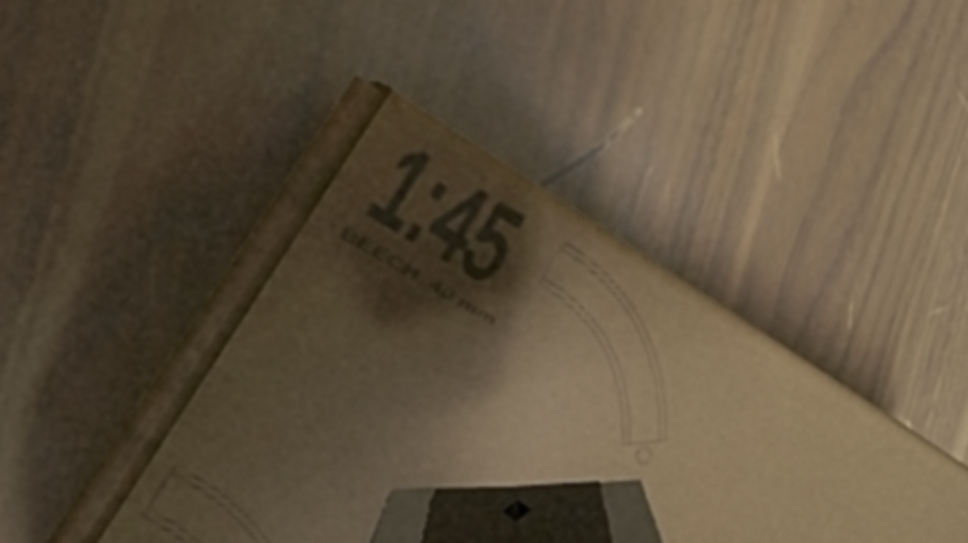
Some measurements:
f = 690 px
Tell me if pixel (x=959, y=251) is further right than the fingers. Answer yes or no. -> Yes
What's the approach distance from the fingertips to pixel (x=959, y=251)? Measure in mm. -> That'd be 150 mm.
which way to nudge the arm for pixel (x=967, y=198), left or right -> Right, that's it.
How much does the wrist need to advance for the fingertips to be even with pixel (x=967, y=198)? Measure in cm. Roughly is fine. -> About 15 cm, forward only.
